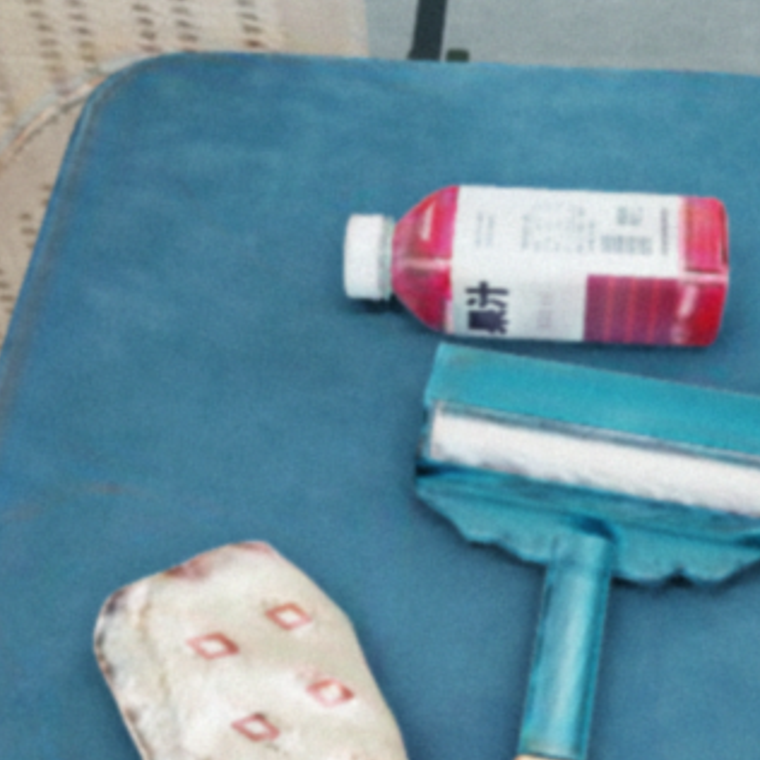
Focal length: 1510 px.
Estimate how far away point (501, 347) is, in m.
0.739
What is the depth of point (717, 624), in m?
0.650
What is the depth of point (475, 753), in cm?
61.5
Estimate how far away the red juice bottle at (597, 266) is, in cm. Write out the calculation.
True size ≈ 16.6 cm
Endpoints: (377, 256), (728, 273)
Size in pixels = √((728 - 377)² + (273 - 256)²) = 351 px
Distance = focal length · true size / size in pixels = 1510 · 16.6 / 351 = 71.4 cm
